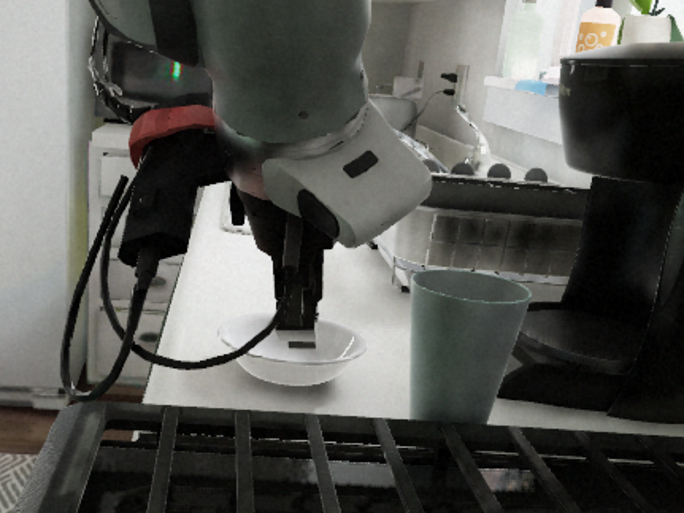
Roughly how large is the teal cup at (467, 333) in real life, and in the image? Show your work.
True span ~ 12.3 cm
Edge pixels: (462, 422), (472, 271)
Apparent span = sqrt((472 - 462)**2 + (422 - 271)**2) = 151 px
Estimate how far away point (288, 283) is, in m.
0.465
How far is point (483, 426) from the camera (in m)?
0.615
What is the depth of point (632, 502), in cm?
52.6
